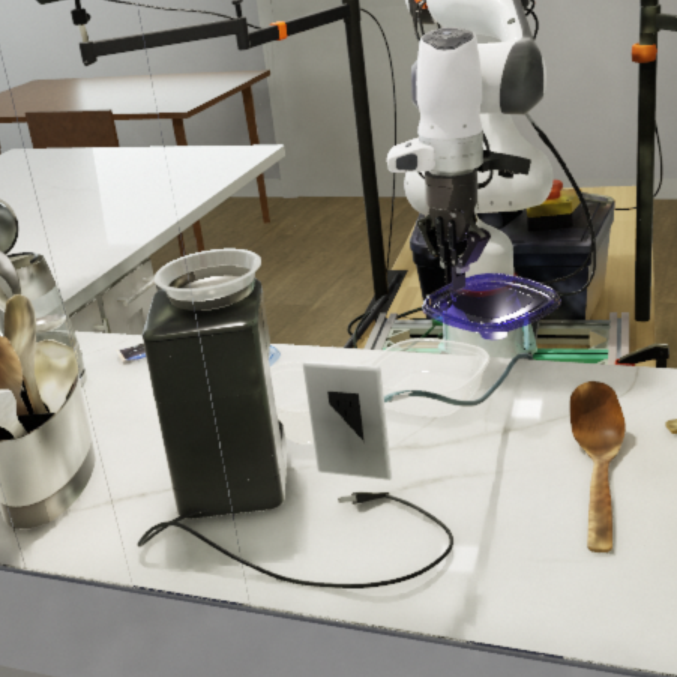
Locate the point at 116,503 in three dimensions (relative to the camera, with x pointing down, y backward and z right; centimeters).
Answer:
(21.4, -134.3, -28.8)

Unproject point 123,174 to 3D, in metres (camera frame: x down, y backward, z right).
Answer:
(-0.452, -2.892, -0.594)

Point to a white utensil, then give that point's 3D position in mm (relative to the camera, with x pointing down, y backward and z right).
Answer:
(3, 406), at (77, -1178, -380)

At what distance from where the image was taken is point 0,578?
1.222m

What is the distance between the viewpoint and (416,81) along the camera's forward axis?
1437 mm

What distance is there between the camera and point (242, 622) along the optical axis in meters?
1.100

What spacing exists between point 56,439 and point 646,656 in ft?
2.449

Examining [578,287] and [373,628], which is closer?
[373,628]

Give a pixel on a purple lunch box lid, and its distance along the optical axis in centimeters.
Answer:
(509, 296), 146.7 centimeters

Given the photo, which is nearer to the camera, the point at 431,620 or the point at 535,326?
the point at 431,620

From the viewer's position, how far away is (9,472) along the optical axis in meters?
1.271

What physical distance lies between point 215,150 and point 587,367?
5.753ft

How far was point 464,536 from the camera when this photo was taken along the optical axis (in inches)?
46.97

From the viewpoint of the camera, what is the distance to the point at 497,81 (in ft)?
4.694

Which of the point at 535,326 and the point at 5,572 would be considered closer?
the point at 5,572

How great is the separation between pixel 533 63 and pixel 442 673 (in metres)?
0.836

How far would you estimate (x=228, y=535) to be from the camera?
1.249 m

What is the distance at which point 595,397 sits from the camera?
1358mm

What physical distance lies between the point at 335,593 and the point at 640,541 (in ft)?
1.130
